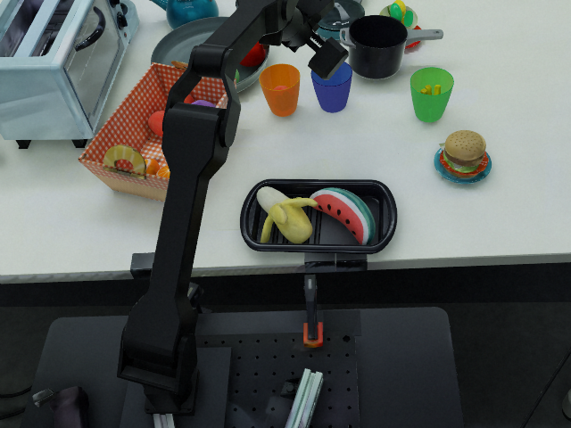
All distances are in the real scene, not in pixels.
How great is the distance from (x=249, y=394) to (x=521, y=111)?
734mm

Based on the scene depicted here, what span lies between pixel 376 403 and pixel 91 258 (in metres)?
0.534

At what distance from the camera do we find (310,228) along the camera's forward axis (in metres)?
1.037

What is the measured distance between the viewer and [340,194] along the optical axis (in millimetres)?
1056

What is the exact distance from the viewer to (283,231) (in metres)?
1.036

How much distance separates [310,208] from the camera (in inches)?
43.46

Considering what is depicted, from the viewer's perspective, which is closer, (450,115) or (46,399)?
(46,399)

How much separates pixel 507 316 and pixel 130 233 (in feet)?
3.777

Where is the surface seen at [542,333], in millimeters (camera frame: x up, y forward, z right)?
(-327, 1759, 702)

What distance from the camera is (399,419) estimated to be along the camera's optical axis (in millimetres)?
847

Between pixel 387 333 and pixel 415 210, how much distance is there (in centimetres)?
24.6

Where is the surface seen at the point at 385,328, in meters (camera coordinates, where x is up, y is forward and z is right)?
(-0.166, 0.933, 0.145)

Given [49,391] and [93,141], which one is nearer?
[49,391]

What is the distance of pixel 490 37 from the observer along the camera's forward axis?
134.4cm

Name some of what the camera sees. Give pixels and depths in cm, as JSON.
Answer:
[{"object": "orange cup", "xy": [279, 105], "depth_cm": 122.1}, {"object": "toy burger", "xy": [459, 150], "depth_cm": 107.1}, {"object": "black pot", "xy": [379, 34], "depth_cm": 132.1}, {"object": "watermelon plushie", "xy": [357, 210], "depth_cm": 103.3}, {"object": "banana plushie", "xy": [270, 198], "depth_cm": 105.1}, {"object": "green cup", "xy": [428, 107], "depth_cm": 116.3}]

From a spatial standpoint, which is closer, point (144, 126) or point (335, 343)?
point (335, 343)

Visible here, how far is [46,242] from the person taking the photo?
3.670 feet

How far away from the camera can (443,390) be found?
0.865 m
